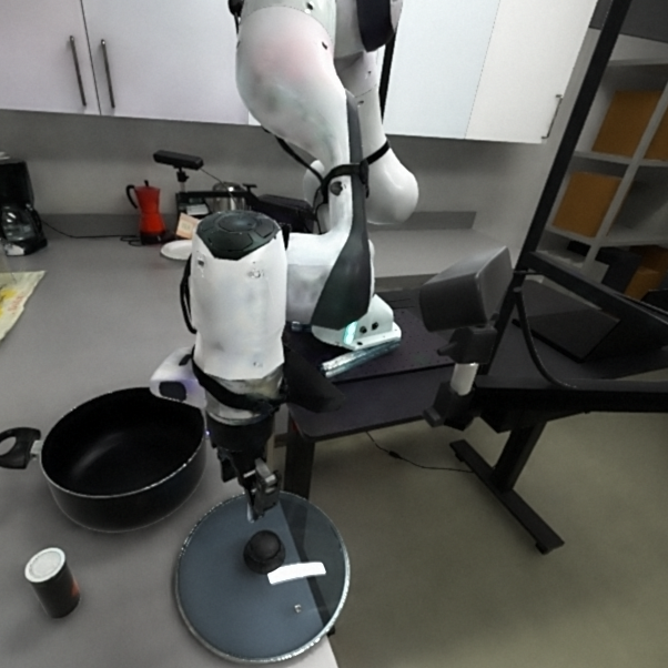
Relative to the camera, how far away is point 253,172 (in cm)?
185.1

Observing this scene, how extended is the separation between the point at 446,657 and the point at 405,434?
1031mm

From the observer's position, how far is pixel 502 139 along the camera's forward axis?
6.269ft

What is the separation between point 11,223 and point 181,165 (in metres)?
0.732

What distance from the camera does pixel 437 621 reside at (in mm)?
1367

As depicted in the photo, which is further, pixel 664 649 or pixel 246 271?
pixel 664 649

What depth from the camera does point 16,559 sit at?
1.685 feet

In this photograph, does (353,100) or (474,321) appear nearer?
(474,321)

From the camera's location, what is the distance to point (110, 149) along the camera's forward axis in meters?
1.580

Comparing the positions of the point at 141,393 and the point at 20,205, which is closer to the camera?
the point at 141,393

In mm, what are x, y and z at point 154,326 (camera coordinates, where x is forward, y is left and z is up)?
(1102, 517, 20)

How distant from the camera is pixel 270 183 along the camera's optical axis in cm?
190.6

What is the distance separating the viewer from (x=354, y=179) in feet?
1.384

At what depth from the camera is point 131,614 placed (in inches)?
18.86

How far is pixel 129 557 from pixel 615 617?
69.15 inches

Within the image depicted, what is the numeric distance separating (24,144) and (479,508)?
7.900 ft

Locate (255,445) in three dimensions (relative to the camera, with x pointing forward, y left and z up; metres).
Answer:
(0.407, 0.083, -0.118)
